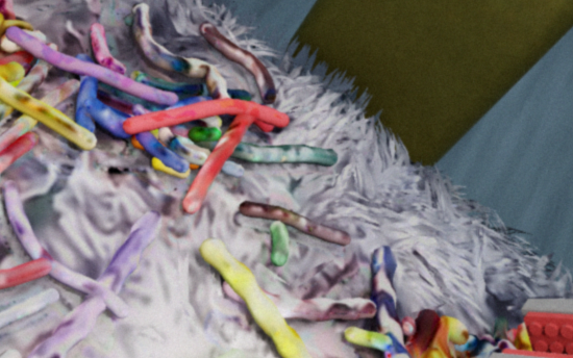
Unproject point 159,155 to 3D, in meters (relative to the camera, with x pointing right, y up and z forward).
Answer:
(-0.049, 0.009, 0.301)

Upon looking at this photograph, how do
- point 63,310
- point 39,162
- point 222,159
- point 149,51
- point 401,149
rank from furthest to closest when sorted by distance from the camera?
point 401,149 > point 149,51 > point 222,159 > point 39,162 > point 63,310

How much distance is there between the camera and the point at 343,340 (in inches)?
11.86

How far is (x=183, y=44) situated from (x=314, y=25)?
214 mm

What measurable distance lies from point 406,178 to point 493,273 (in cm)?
5.8

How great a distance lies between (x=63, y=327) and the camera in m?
0.24

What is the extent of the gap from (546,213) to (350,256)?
53.74 inches

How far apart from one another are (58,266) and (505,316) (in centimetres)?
19.5

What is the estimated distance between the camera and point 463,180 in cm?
153.9

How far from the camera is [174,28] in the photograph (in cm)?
35.5

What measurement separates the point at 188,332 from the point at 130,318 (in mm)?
20

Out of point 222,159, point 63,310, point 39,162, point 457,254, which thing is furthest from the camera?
point 457,254

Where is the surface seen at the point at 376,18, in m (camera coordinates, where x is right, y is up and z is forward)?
(0.061, 0.108, 0.524)

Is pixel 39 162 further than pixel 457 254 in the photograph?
No

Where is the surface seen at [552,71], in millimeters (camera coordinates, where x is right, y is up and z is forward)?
(662, 269, 1954)

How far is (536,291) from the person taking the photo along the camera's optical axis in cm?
36.7

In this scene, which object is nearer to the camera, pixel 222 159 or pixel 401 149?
pixel 222 159

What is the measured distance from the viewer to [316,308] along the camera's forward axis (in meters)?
0.29

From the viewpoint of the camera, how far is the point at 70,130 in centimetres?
28.7

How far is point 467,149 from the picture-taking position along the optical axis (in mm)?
1604

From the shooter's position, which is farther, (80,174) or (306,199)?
(306,199)

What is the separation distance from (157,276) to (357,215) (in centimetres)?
9.8

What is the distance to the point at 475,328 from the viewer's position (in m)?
0.34
